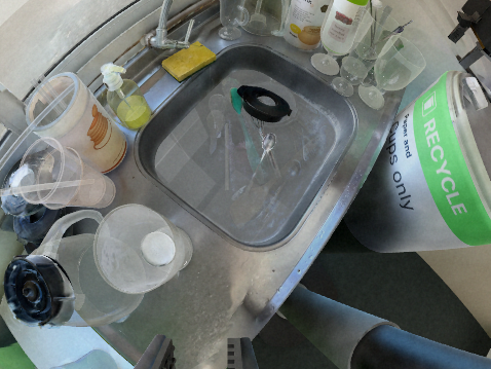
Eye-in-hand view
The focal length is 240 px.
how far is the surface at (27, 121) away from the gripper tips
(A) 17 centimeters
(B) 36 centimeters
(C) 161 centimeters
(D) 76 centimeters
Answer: B
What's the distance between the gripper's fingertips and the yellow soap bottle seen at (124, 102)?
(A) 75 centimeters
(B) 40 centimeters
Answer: B
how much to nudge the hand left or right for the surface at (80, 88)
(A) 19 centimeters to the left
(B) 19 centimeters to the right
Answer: A
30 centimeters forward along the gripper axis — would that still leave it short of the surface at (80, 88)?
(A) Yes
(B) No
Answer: B
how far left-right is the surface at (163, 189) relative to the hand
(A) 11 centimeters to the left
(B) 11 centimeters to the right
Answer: A
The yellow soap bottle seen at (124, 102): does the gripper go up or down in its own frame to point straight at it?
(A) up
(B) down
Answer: A
